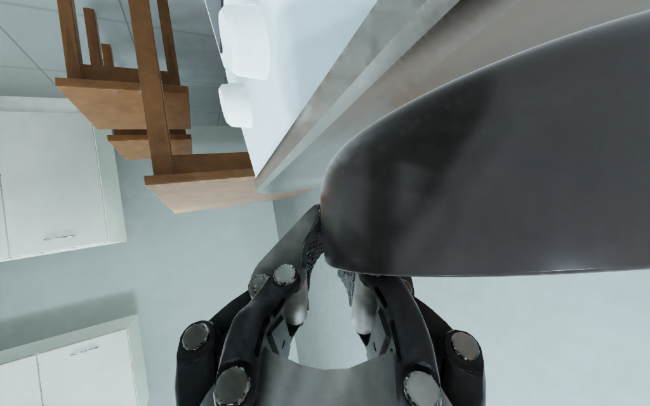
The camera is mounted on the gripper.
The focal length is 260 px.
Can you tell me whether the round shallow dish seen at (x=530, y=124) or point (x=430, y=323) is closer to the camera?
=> round shallow dish seen at (x=530, y=124)
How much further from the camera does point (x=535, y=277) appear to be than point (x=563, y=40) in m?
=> 0.525
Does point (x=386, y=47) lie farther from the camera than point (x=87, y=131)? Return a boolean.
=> false
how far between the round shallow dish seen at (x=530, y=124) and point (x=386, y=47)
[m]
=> 0.036
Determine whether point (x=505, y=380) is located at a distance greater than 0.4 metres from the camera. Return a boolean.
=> true
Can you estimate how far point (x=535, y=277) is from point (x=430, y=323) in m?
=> 0.670
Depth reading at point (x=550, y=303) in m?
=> 0.559
